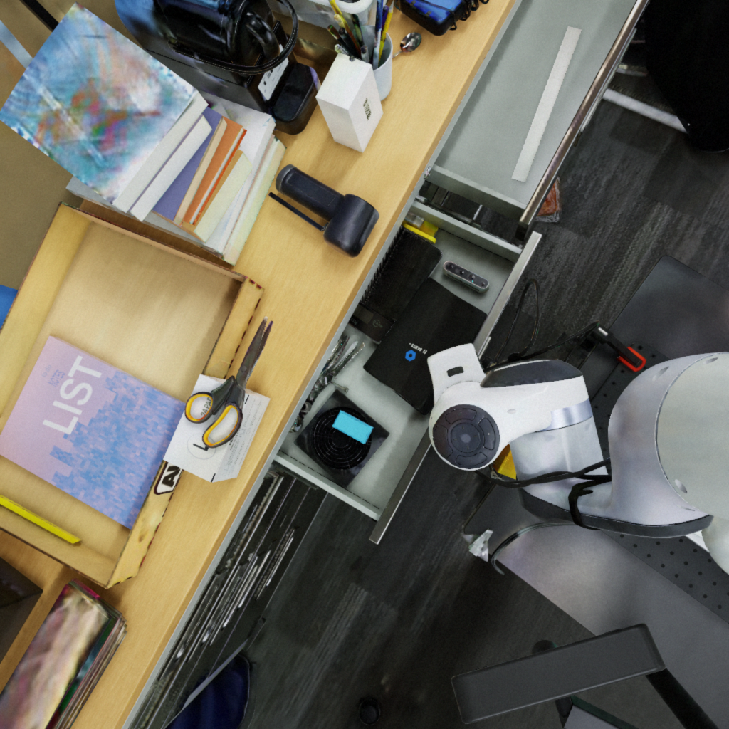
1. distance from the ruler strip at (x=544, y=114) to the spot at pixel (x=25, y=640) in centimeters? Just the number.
125.9
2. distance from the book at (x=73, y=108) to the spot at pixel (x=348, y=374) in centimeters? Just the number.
57.4
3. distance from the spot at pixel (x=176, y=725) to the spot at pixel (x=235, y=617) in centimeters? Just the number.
53.2
